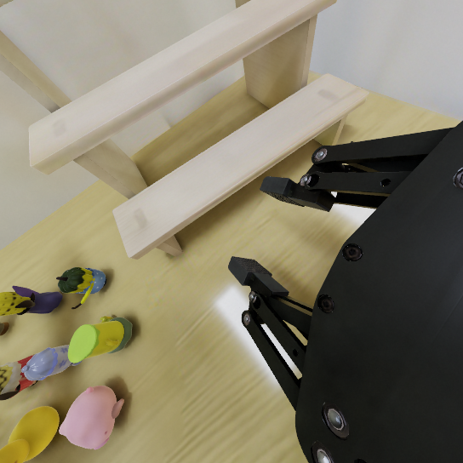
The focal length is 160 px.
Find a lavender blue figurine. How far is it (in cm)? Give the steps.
Pixel: (41, 369)
Opposite edges: (44, 349), (55, 373)
Span in pixels = √((55 − 44)² + (373 − 349)²) = 26 px
Actual span ≈ 2.4 cm
Distance from the camera = focal length × actual span ÷ span in pixels = 160 × 2.4 ÷ 26 = 14.8 cm
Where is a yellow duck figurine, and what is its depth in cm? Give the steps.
Pixel: (29, 429)
Opposite edges: (9, 437), (34, 456)
Span in pixels = √((34 − 9)² + (456 − 437)²) = 31 px
Actual span ≈ 2.7 cm
Distance from the camera = focal length × actual span ÷ span in pixels = 160 × 2.7 ÷ 31 = 13.9 cm
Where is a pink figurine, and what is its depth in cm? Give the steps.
Pixel: (99, 411)
Opposite edges: (71, 406), (113, 426)
Span in pixels = √((113 − 71)² + (426 − 406)²) = 47 px
Actual span ≈ 3.7 cm
Distance from the camera = focal length × actual span ÷ span in pixels = 160 × 3.7 ÷ 47 = 12.6 cm
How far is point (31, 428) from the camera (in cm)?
13.9
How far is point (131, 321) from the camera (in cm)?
17.8
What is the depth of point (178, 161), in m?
0.259
